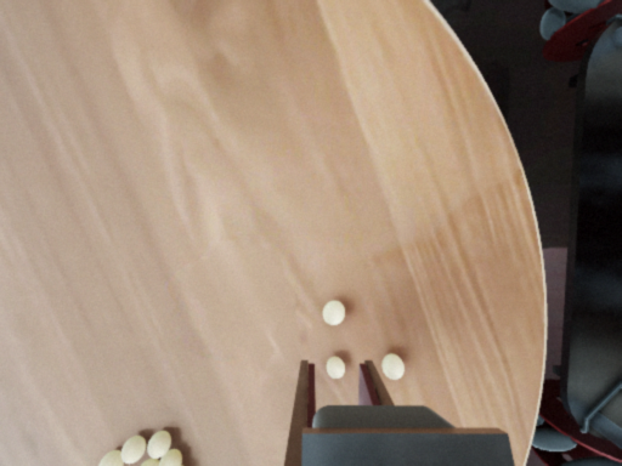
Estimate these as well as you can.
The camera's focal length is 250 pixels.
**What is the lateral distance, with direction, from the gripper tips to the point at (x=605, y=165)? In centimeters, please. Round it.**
34 to the right

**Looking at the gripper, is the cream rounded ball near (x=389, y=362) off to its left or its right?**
right

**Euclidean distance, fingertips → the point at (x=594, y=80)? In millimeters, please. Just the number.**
438

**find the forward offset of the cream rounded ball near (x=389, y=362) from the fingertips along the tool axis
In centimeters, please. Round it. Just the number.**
3

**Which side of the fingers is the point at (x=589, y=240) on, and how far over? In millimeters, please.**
330 to the right

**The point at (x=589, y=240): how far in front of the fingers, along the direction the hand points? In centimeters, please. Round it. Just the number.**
19

